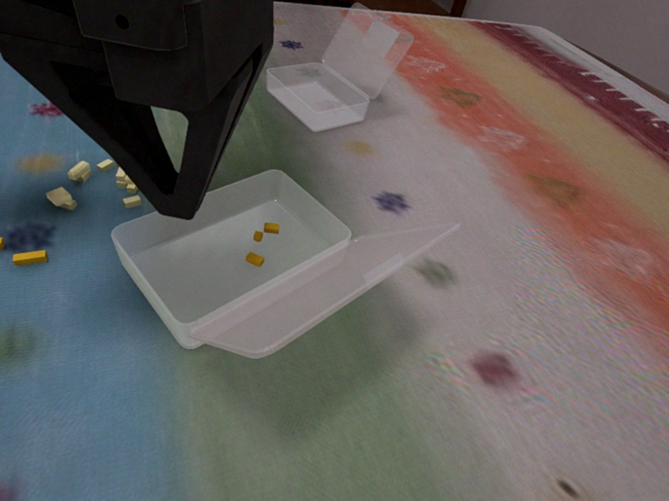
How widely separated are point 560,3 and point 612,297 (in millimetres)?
1498

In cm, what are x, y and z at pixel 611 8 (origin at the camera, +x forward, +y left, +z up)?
(120.5, -80.0, 70.2)

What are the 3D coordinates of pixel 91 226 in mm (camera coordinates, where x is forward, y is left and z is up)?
(210, 123, 12)

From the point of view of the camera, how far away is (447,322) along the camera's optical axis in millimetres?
206

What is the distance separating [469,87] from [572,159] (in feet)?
0.418

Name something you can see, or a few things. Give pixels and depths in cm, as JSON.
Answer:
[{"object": "small clear box", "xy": [345, 59], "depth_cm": 33.9}, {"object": "yellow block", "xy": [35, 257], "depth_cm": 18.7}, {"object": "translucent box", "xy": [166, 270], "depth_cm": 19.8}]

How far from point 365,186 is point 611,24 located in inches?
53.93

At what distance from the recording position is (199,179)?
0.502 ft

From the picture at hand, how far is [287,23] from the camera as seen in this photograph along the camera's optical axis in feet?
1.478

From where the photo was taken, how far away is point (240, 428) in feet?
0.509

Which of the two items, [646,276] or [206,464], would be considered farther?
[646,276]

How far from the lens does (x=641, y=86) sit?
50.6 cm

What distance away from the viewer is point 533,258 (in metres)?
0.250

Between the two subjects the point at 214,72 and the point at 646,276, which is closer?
the point at 214,72

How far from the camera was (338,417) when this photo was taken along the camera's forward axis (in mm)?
164

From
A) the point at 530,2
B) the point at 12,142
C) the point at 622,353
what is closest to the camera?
the point at 622,353

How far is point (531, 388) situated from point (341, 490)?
0.099 m

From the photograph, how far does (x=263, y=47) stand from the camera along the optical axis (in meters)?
0.133
